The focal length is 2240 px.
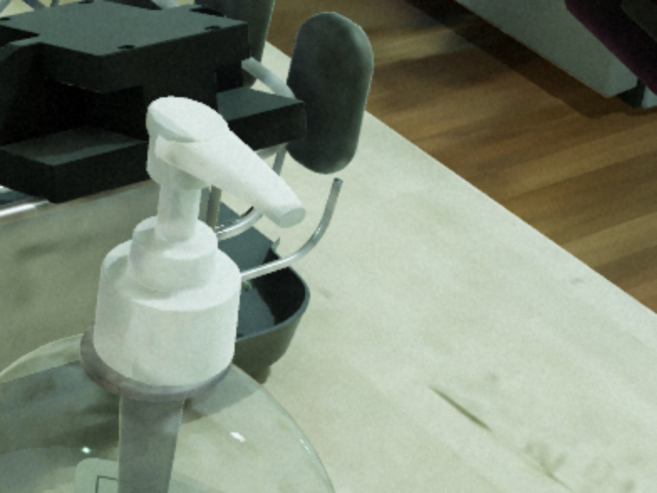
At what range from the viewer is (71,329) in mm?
731

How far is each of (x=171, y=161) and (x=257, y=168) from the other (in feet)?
0.064

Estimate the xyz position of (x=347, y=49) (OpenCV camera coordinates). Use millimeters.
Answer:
(7, -70, 799)

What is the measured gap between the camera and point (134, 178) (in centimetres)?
71.3

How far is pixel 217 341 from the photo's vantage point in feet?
1.557

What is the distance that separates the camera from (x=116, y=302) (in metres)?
0.469

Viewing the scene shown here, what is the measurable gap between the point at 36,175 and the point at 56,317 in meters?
0.051

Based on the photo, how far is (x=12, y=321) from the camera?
71.2 cm

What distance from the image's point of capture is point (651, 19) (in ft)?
4.267

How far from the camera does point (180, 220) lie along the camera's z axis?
0.466 meters

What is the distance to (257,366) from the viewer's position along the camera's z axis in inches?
32.47

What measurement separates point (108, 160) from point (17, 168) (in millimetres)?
30

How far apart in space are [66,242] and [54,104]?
49 mm

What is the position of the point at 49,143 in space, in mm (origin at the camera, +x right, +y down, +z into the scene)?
(-90, -33, 720)

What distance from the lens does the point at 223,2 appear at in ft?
2.775

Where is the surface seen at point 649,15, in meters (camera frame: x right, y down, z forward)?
(0.187, -0.134, 1.302)

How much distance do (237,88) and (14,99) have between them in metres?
0.090

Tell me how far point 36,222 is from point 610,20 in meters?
0.738
